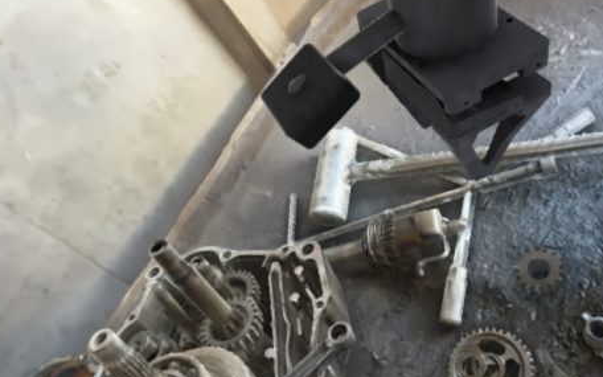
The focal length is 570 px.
What is the depth value of pixel [394, 54] (inches)? Answer: 12.3 inches from the camera.
nearer the camera? the kick start shaft at [409, 244] or the hammer at [340, 172] Answer: Looks like the kick start shaft.
Is pixel [601, 326] nearer than 9 inches to the camera or not? Yes or no? Answer: No
